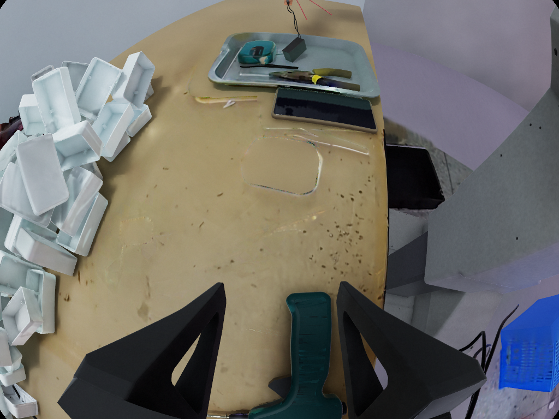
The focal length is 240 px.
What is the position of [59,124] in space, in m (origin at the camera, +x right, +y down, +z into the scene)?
(-0.322, -0.125, 0.225)

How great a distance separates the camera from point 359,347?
0.086m

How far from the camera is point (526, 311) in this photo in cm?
78.5

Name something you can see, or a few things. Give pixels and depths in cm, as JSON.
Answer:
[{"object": "loose white enclosure", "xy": [101, 85], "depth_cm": 26.4}, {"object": "smartphone", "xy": [291, 108], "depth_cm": 33.3}, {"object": "teal rounded block", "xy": [254, 54], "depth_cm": 38.0}]

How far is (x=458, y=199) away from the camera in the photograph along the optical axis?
35.6cm

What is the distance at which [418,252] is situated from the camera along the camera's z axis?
1.638ft

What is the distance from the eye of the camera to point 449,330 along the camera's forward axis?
0.493 m

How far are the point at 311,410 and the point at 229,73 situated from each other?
1.677 ft

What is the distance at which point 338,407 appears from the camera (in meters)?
0.162

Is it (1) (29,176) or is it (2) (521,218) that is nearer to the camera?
(1) (29,176)

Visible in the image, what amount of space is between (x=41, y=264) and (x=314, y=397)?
334 mm

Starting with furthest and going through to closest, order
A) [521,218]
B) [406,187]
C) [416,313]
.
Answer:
[406,187] → [416,313] → [521,218]

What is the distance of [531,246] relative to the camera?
160 mm

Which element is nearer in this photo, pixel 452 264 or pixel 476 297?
pixel 452 264

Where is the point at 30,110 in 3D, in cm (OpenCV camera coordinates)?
(-43.2, -17.2, 22.0)

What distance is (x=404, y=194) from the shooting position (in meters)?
1.131

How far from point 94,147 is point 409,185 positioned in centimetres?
131.8

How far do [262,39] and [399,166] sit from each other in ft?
3.470
